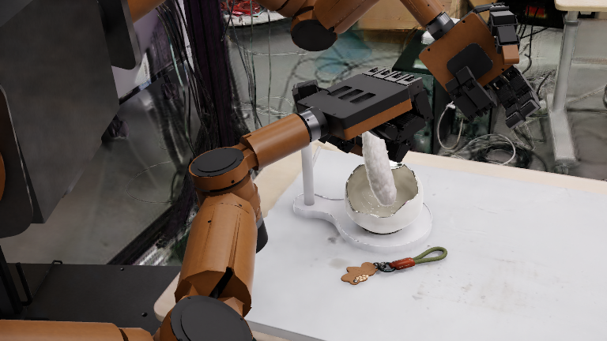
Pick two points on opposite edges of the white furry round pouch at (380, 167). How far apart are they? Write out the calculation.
Real size ≈ 3.8 cm
Opposite edges: (366, 171), (390, 165)
Apparent size = √((390 - 366)² + (171 - 165)²) = 25 px
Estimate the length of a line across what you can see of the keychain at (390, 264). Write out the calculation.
Real size ≈ 18.8 cm
Opposite edges: (340, 278), (446, 250)
Apparent size = √((446 - 340)² + (278 - 250)²) = 110 px
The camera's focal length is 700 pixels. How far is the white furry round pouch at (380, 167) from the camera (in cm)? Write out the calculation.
Depth = focal length × real size / apparent size = 700 × 3.8 / 25 = 106.4 cm
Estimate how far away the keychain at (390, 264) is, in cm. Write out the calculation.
Depth = focal length × real size / apparent size = 700 × 18.8 / 110 = 119.6 cm
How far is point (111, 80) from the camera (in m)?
1.176
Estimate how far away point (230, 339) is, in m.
0.727
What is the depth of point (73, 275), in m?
1.538
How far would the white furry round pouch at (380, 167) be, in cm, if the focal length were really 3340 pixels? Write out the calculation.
Depth = focal length × real size / apparent size = 3340 × 3.8 / 25 = 507.7 cm
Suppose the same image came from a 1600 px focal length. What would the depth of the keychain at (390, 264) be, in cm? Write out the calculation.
Depth = focal length × real size / apparent size = 1600 × 18.8 / 110 = 273.5 cm
